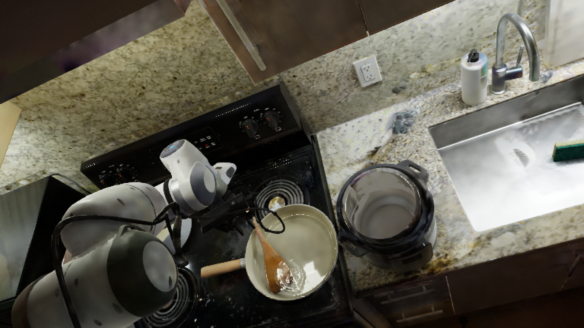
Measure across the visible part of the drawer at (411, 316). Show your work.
Real span: about 25.6 cm
Edge pixels: (388, 322), (452, 307)
Apparent span = sqrt((452 - 388)^2 + (322 - 307)^2) = 66 px
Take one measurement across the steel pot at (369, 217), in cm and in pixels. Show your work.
Real span: about 20.0 cm
Edge pixels: (341, 205), (420, 205)
Apparent span = 420 - 341 = 79 px
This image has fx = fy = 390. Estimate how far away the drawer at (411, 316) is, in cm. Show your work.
Depth = focal length * real span / apparent span = 390 * 25.6 / 66 = 151.3 cm
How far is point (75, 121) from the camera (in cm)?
127.0
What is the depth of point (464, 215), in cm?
111.7
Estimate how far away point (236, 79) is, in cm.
122.0
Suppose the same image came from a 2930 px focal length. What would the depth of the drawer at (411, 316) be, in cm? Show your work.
Depth = focal length * real span / apparent span = 2930 * 25.6 / 66 = 1136.5 cm
